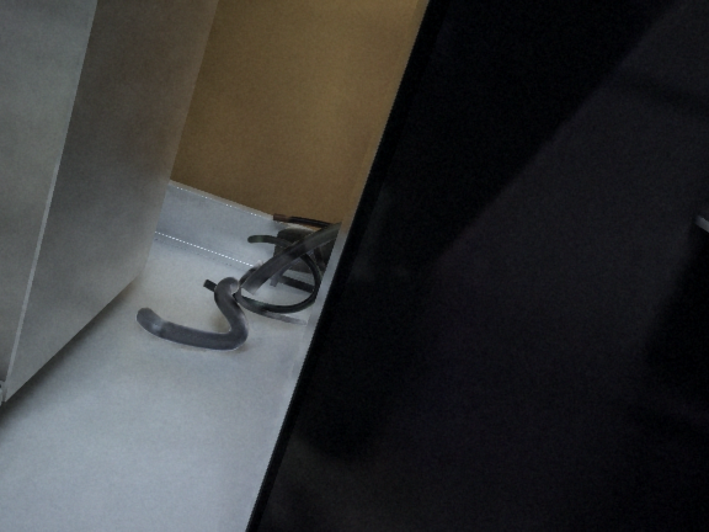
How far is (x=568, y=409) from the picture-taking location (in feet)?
0.892

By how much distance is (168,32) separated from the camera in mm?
439

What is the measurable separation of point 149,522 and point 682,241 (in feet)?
0.820

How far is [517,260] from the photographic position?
10.21 inches

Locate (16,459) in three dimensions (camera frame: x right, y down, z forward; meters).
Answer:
(-0.155, 0.089, 0.358)

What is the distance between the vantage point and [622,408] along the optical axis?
0.271 meters

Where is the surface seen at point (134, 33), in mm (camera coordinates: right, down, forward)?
(-107, -113, 380)

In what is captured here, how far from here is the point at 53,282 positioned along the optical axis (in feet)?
1.259

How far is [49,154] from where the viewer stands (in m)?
0.336

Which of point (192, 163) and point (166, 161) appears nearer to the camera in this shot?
point (166, 161)

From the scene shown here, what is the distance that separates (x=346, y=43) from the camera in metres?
0.679

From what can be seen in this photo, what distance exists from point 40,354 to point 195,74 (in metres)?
0.236

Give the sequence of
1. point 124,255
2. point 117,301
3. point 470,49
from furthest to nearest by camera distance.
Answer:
1. point 117,301
2. point 124,255
3. point 470,49

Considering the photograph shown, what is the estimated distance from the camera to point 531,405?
0.893 ft

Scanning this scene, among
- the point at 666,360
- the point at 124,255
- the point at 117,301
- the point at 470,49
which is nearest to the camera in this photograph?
the point at 470,49

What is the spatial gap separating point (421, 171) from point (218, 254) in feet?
1.597

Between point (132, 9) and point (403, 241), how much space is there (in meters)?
0.194

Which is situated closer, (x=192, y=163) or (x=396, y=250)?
(x=396, y=250)

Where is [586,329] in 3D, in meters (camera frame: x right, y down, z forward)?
(0.077, 0.021, 0.264)

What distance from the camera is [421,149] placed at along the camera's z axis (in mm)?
252

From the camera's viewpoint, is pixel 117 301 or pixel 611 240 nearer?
pixel 611 240

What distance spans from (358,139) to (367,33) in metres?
0.090

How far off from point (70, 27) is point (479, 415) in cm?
22.4
